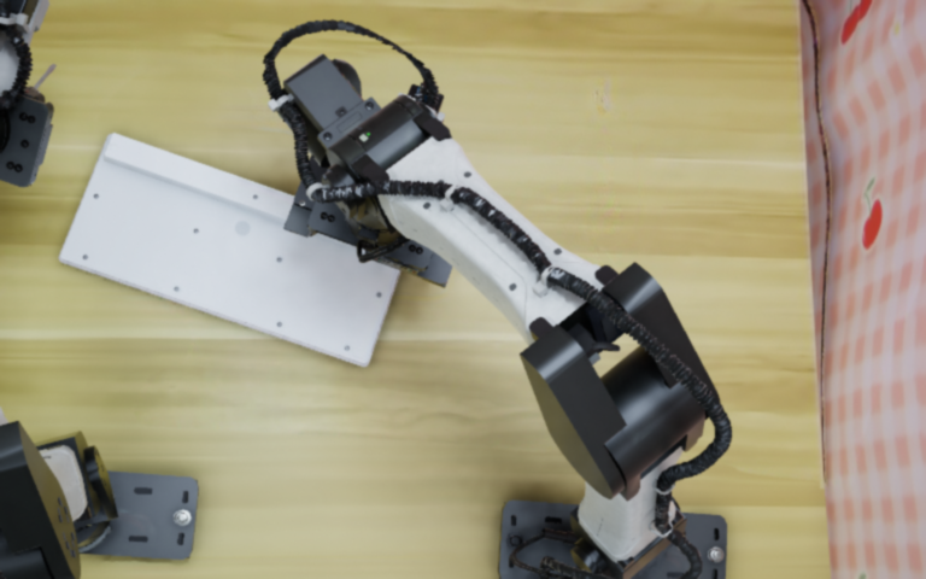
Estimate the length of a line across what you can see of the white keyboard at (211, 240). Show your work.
True size ≈ 28.4 cm
Edges: (83, 196), (389, 303)
Size in pixels = √((389 − 83)² + (303 − 196)²) = 324 px
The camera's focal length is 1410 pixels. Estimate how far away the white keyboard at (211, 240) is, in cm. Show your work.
Distance from the camera = focal length × true size / size in pixels = 1410 × 28.4 / 324 = 123.6 cm
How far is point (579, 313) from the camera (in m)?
0.836
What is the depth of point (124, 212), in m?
1.234
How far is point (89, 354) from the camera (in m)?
1.219
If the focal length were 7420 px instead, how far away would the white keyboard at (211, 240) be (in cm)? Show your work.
Distance from the camera = focal length × true size / size in pixels = 7420 × 28.4 / 324 = 650.4 cm
